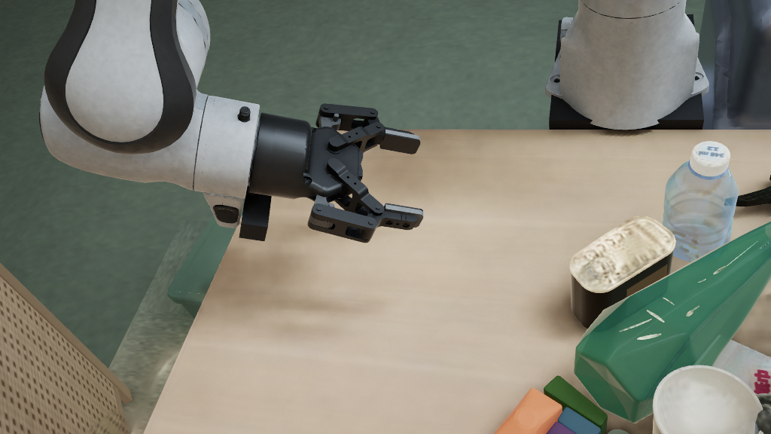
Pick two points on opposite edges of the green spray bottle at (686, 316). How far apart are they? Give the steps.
True size ≈ 7.7 cm
Endpoints: (658, 280), (718, 357)
Size in the image = sqrt((718 - 658)^2 + (357 - 280)^2) = 98 px
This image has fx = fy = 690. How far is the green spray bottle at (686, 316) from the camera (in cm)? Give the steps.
Depth = focal length * true size / size in the image = 690 * 7.7 / 98 = 54.2 cm
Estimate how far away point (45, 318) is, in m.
1.330
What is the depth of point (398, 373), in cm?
66.1
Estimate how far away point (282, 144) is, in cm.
60.9
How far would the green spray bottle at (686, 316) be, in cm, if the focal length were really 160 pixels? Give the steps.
Depth = focal length * true size / size in the image = 160 * 7.7 / 98 = 12.6 cm
